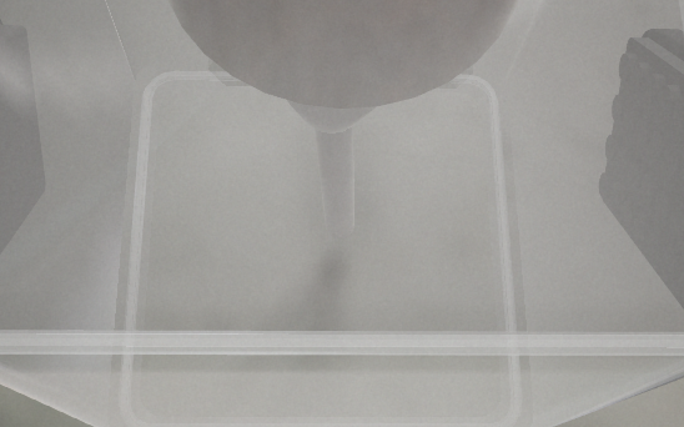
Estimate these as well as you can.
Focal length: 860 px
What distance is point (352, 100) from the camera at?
I'd estimate 6.2 cm.
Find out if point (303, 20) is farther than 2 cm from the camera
yes
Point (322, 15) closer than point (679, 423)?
yes
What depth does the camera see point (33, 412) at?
It's about 13.1 cm away.
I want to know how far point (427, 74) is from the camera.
I'd say 6.1 cm.
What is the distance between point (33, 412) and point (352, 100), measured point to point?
I get 9.2 cm.
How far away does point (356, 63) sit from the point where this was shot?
That's 5.7 cm.
